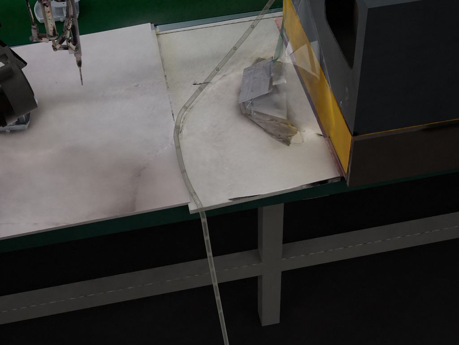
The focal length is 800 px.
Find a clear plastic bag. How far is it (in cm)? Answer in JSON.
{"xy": [266, 81], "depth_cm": 110.3}
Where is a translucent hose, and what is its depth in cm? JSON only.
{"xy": [188, 104], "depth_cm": 114.8}
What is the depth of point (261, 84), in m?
1.105
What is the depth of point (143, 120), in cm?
113.8
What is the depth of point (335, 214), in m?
1.997
